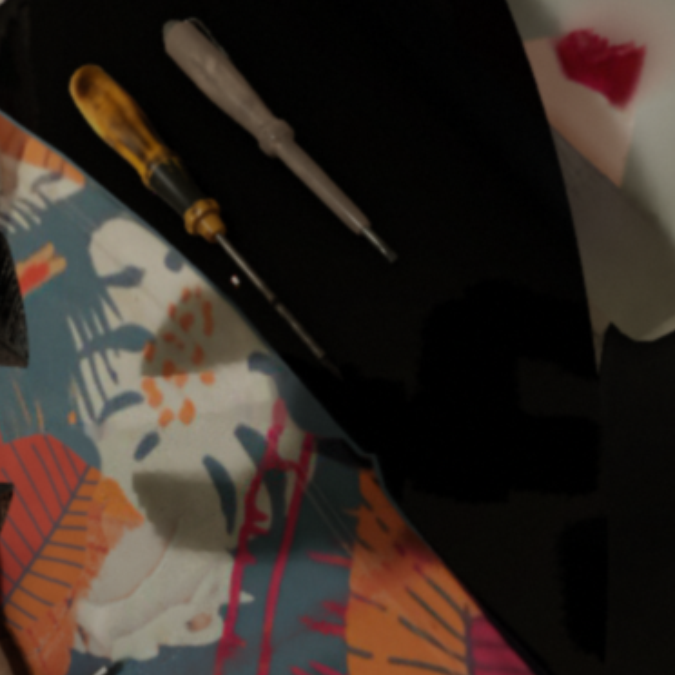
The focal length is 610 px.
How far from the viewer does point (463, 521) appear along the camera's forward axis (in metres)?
0.197

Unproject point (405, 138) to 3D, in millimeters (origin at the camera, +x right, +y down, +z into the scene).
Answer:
(20, -66, 225)

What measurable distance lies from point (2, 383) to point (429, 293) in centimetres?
18.2

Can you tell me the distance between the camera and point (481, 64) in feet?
0.731

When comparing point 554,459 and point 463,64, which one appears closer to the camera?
point 554,459

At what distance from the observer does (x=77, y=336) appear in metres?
0.242

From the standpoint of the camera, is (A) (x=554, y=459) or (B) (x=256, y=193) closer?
(A) (x=554, y=459)

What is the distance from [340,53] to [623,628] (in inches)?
23.08

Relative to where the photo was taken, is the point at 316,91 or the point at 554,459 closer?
the point at 554,459

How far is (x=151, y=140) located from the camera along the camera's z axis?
23.3 cm

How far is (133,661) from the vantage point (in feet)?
0.692

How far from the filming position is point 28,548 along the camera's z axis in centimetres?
23.0

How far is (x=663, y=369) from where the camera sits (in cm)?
64.3

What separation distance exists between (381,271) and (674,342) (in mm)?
516

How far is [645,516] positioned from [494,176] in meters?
0.516

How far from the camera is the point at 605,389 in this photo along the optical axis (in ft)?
2.136

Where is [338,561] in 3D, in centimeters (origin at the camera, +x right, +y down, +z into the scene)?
(-0.1, 7.5, 20.1)

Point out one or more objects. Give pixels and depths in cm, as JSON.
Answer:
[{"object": "tester screwdriver", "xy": [229, 86], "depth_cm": 23.0}]
